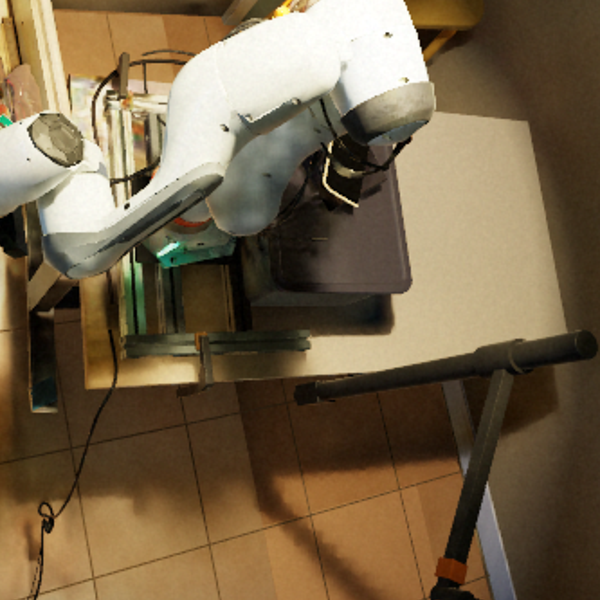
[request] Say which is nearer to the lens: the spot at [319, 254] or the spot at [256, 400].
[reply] The spot at [319, 254].
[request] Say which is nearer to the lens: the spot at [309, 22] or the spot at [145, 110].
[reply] The spot at [309, 22].
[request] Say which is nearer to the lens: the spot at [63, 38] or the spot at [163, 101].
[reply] The spot at [163, 101].
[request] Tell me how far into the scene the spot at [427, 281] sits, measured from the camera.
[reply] 1.74 meters.
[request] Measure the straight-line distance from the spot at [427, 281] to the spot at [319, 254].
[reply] 0.45 meters.
